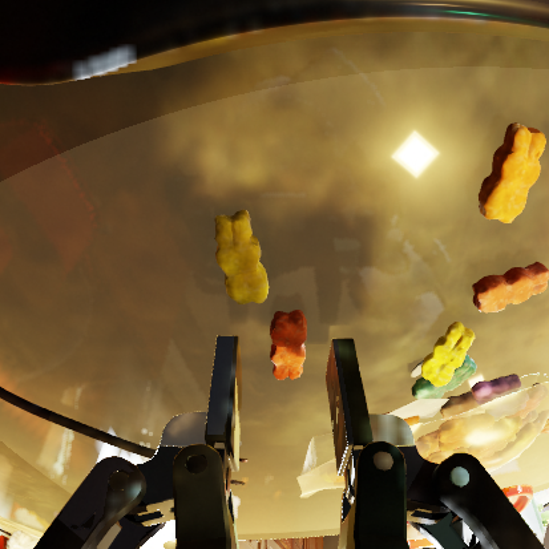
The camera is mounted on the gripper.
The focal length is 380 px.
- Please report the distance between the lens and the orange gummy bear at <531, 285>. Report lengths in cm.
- I'd say 11 cm.
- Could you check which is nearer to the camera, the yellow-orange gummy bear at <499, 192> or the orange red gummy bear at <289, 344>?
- I'd say the yellow-orange gummy bear.
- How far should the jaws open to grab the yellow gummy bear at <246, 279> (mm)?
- It measures about 12 mm.
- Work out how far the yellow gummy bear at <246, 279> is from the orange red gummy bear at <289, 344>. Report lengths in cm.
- About 3 cm apart.
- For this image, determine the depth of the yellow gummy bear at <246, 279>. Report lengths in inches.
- About 4 in.
